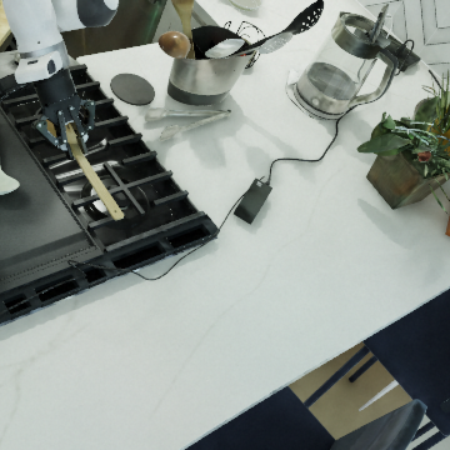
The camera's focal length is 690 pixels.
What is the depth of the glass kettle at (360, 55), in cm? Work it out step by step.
True size ≈ 28.8 cm
Edge pixels: (326, 112), (387, 12)
Size in pixels = sqrt((387 - 326)^2 + (112 - 12)^2) = 117 px
Distance = focal length * true size / size in pixels = 690 * 28.8 / 117 = 169.8 cm
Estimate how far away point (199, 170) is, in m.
1.57
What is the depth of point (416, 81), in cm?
211.2
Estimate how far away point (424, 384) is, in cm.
170.4
